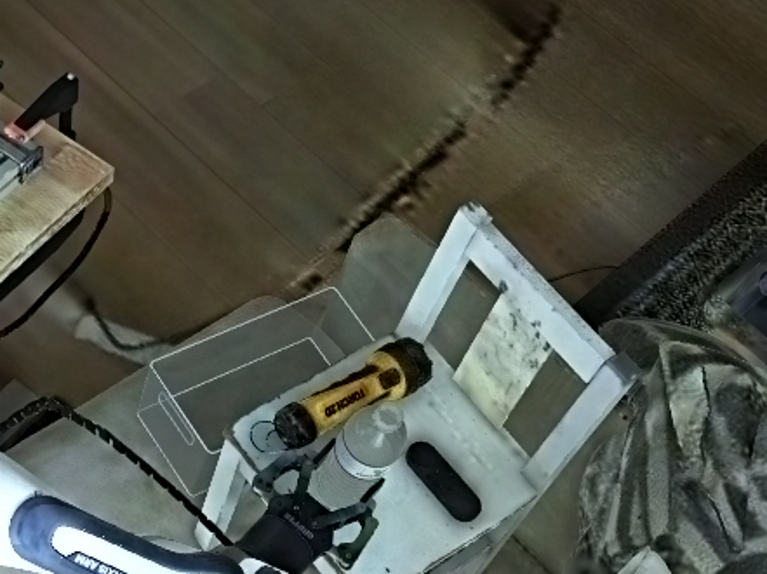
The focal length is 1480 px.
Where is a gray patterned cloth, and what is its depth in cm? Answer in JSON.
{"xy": [651, 442], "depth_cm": 175.0}
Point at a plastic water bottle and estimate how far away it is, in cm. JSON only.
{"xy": [360, 447], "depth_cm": 152.8}
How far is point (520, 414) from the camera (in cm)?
193.3
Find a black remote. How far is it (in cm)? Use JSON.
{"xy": [447, 477], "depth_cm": 171.2}
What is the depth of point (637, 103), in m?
3.05
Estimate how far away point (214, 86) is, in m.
2.94
